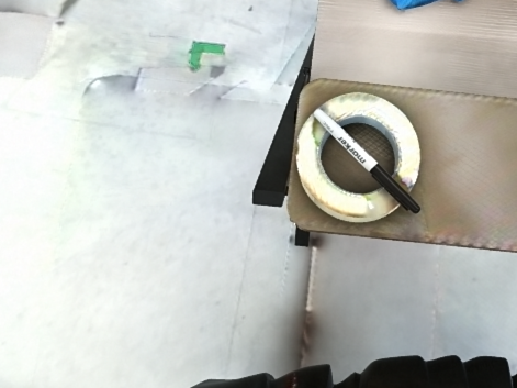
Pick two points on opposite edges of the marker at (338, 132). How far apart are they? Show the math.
Physical size ~ 7.4 cm
Endpoints: (316, 110), (372, 166)
Size in pixels = sqrt((372 - 316)**2 + (166 - 110)**2) = 79 px
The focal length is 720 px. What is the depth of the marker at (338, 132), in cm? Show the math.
Depth = focal length * physical size / size in pixels = 720 * 7.4 / 79 = 67.4 cm
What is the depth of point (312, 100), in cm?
70.4
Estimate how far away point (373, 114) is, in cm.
68.0
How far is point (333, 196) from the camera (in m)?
0.665
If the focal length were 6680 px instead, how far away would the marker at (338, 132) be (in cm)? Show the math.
Depth = focal length * physical size / size in pixels = 6680 * 7.4 / 79 = 625.7 cm
